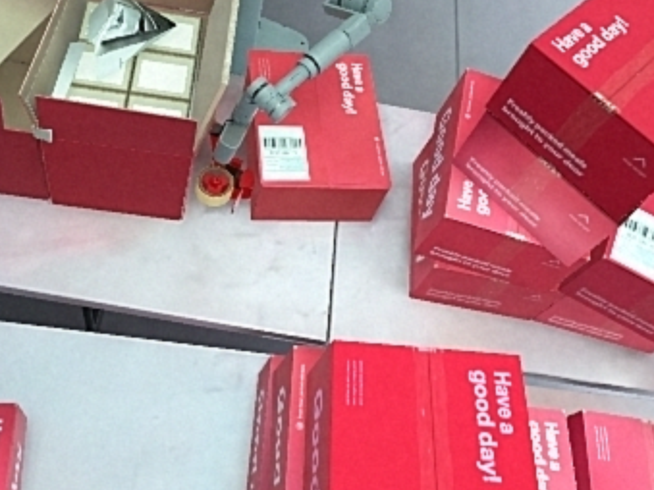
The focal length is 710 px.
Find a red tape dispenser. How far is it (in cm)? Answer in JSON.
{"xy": [234, 180], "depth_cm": 178.1}
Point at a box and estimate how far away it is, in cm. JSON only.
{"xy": [114, 85], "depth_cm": 154.6}
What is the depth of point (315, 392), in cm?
113.8
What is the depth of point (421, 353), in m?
1.074
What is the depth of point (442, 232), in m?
1.483
